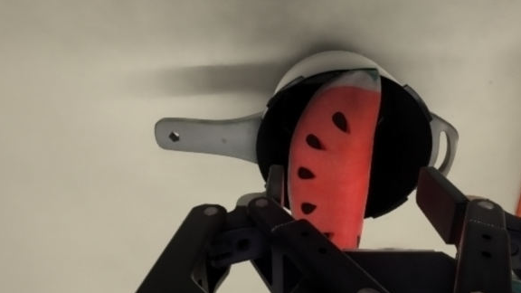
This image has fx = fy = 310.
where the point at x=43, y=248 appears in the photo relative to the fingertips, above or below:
below
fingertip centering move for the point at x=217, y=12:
left 4 inches; up 4 inches
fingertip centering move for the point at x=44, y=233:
left 13 inches; down 6 inches
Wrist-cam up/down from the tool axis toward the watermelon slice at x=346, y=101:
up
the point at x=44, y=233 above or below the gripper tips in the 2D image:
below
